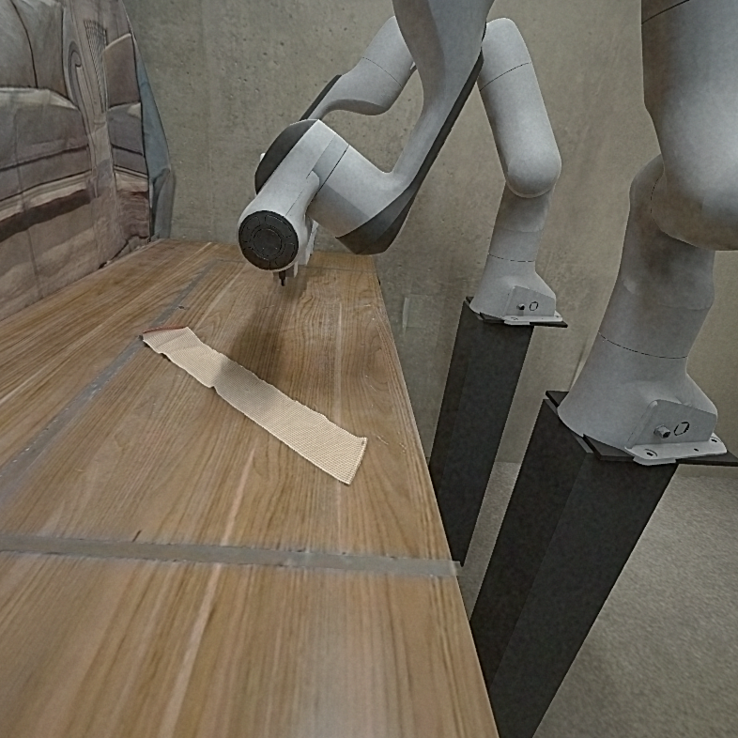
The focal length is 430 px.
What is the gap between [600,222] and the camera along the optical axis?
1.523 m

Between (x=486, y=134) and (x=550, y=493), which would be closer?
(x=550, y=493)

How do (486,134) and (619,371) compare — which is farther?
(486,134)

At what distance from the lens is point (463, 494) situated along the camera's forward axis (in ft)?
4.330

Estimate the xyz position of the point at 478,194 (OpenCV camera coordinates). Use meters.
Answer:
(0.362, -0.584, 1.460)

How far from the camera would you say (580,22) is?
1259 mm

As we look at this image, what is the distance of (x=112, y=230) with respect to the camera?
1167mm

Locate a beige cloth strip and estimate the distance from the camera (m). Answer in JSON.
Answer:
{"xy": [226, 377], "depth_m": 0.677}

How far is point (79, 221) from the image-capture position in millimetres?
982

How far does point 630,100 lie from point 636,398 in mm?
1238

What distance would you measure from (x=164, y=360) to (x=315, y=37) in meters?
1.104

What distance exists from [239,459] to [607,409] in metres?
0.498

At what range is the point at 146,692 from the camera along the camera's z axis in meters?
0.298

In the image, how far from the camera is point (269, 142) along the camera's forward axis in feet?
4.447

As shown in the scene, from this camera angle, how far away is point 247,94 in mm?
1293

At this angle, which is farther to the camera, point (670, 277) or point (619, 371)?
point (619, 371)

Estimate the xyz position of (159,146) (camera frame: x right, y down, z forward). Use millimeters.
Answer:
(-647, -685, 1292)

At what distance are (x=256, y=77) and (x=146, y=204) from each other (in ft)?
1.680
